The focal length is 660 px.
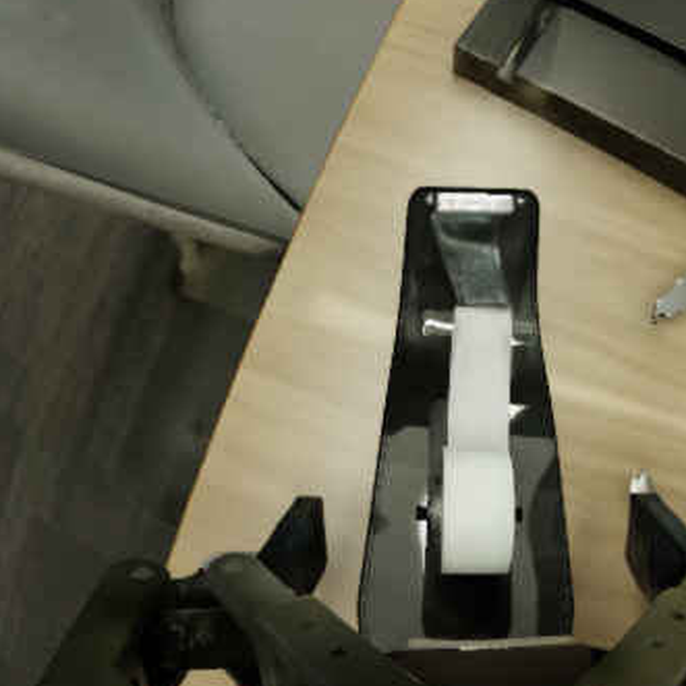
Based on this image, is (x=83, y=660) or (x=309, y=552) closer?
(x=83, y=660)

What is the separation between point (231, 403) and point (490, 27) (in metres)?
0.19

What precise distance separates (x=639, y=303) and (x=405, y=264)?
4.17 inches

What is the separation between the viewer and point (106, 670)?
0.09m

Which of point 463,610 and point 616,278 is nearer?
point 463,610

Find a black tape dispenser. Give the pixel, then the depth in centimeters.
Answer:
(477, 411), 19.7 centimeters

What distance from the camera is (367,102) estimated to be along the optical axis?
10.90 inches

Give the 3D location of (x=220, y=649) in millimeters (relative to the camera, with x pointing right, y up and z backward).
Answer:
(-26, -62, -124)

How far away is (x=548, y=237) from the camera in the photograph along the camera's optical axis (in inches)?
10.05

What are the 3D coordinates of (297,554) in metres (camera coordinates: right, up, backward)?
(-0.011, -0.048, -0.145)

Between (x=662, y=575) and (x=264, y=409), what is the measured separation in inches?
6.51

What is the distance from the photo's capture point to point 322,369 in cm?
25.8

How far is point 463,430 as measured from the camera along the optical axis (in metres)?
0.20

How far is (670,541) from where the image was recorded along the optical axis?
0.13 metres

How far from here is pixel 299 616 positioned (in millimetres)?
104

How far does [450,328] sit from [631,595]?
12.9cm

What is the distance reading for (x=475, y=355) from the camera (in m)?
0.20

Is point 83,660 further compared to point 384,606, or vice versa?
point 384,606
